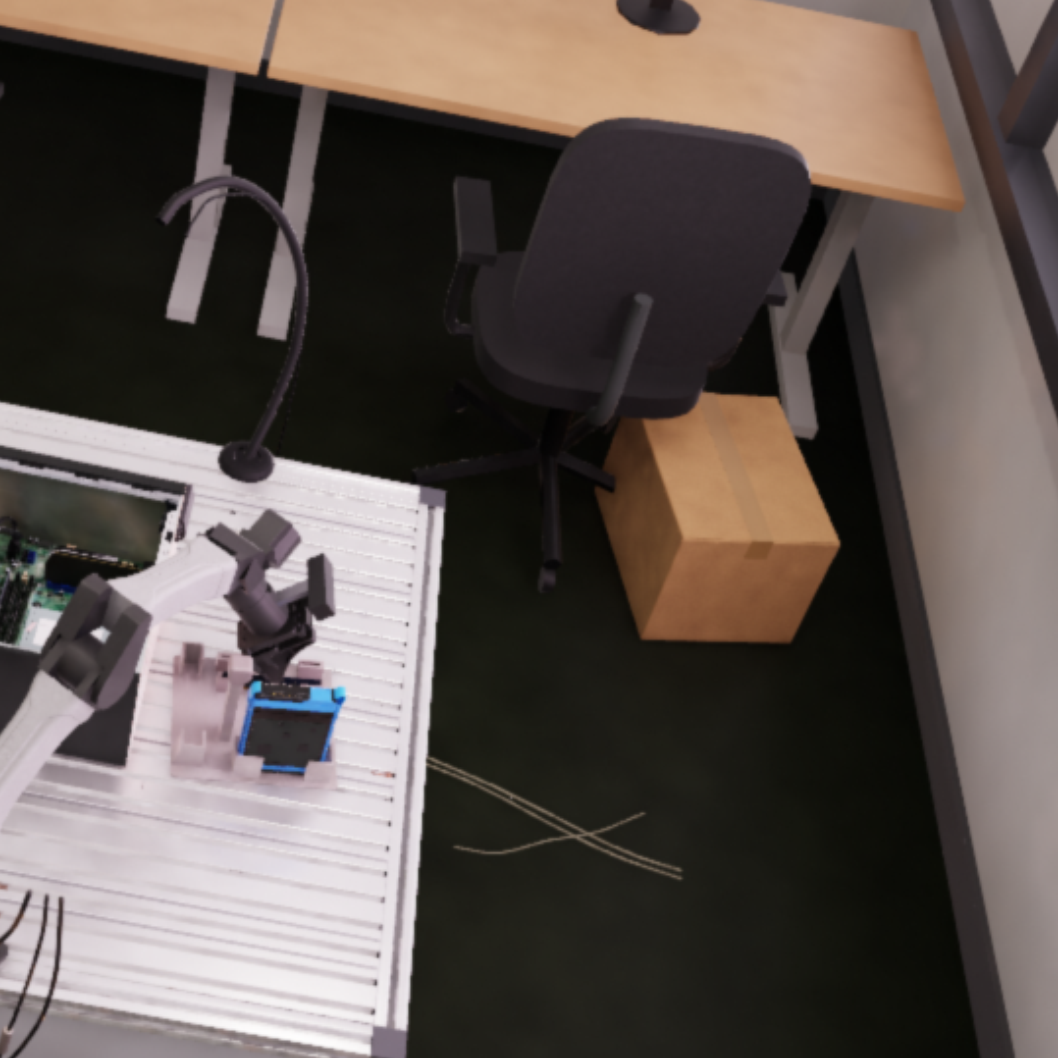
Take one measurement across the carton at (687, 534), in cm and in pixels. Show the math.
Physical span ≈ 45.1 cm
Endpoints: (615, 557), (819, 494)
Span in pixels = √((819 - 615)² + (557 - 494)²) = 214 px
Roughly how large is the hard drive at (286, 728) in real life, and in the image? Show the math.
Physical span ≈ 11.1 cm
Endpoints: (243, 726), (331, 732)
Span in pixels = √((331 - 243)² + (732 - 726)²) = 88 px
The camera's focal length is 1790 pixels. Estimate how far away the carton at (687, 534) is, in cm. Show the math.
Distance from the camera = focal length × physical span / span in pixels = 1790 × 45.1 / 214 = 377.2 cm
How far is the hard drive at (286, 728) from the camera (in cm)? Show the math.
Distance from the camera = focal length × physical span / span in pixels = 1790 × 11.1 / 88 = 225.8 cm
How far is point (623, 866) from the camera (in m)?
3.338
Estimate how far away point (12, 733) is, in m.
1.995
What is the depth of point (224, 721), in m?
2.303
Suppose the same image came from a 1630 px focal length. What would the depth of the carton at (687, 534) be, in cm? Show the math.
Distance from the camera = focal length × physical span / span in pixels = 1630 × 45.1 / 214 = 343.5 cm
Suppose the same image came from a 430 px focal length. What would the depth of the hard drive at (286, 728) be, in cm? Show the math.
Distance from the camera = focal length × physical span / span in pixels = 430 × 11.1 / 88 = 54.2 cm
